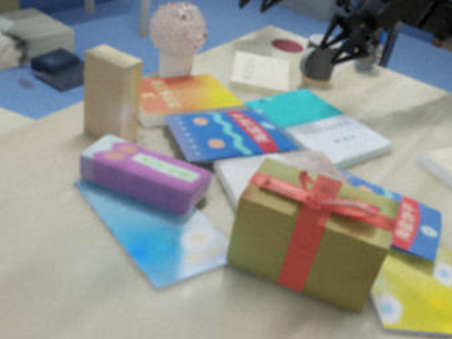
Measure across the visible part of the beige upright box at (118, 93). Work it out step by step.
True size ≈ 10.3 cm
Opposite edges: (83, 91), (140, 95)
Apparent size = √((140 - 83)² + (95 - 91)²) = 57 px
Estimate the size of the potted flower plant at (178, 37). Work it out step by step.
True size ≈ 15.4 cm
Opposite edges: (176, 1), (182, 75)
Apparent size = √((182 - 176)² + (75 - 1)²) = 74 px
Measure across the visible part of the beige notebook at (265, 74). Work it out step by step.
True size ≈ 13.7 cm
Opposite edges: (233, 68), (288, 79)
Apparent size = √((288 - 233)² + (79 - 68)²) = 56 px
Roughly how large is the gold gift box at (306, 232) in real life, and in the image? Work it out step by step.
True size ≈ 20.5 cm
Opposite edges: (237, 208), (384, 259)
Apparent size = √((384 - 237)² + (259 - 208)²) = 156 px
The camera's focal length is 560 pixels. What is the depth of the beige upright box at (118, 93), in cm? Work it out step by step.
Distance from the camera = focal length · true size / apparent size = 560 · 10.3 / 57 = 101.2 cm
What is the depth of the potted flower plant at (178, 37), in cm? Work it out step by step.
Distance from the camera = focal length · true size / apparent size = 560 · 15.4 / 74 = 116.5 cm
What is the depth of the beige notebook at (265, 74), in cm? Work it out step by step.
Distance from the camera = focal length · true size / apparent size = 560 · 13.7 / 56 = 137.0 cm
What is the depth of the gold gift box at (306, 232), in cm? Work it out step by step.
Distance from the camera = focal length · true size / apparent size = 560 · 20.5 / 156 = 73.6 cm
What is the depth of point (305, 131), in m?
1.154
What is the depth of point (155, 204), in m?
0.892
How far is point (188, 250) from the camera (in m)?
0.830
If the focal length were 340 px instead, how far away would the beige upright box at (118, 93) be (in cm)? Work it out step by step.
Distance from the camera = focal length · true size / apparent size = 340 · 10.3 / 57 = 61.4 cm
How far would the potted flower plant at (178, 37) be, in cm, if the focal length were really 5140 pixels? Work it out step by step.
Distance from the camera = focal length · true size / apparent size = 5140 · 15.4 / 74 = 1069.7 cm
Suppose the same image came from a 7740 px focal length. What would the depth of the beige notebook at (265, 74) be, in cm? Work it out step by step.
Distance from the camera = focal length · true size / apparent size = 7740 · 13.7 / 56 = 1893.5 cm
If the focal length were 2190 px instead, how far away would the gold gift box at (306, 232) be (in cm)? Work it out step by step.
Distance from the camera = focal length · true size / apparent size = 2190 · 20.5 / 156 = 287.8 cm
